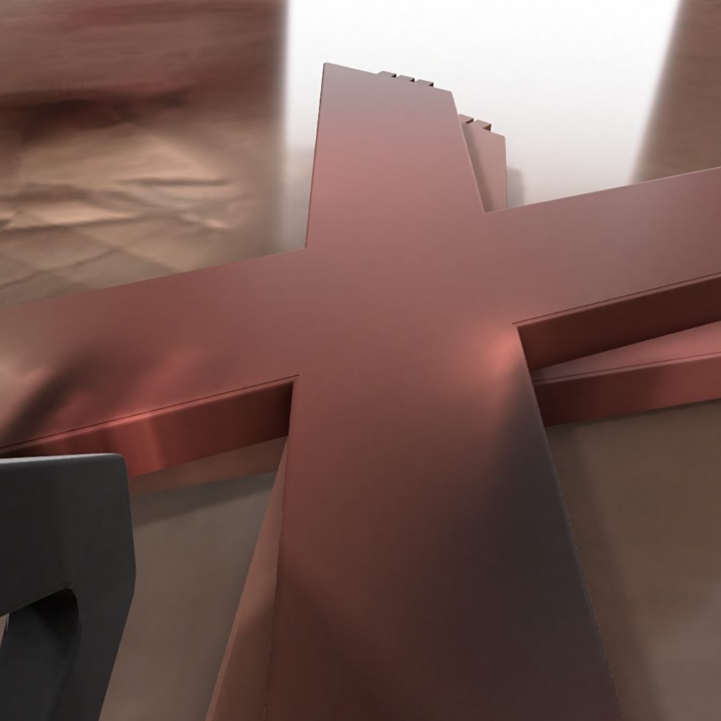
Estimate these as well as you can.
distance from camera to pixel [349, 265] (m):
0.134
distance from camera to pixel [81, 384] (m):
0.110
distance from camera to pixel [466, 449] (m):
0.100
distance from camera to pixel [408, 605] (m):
0.082
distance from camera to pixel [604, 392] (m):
0.131
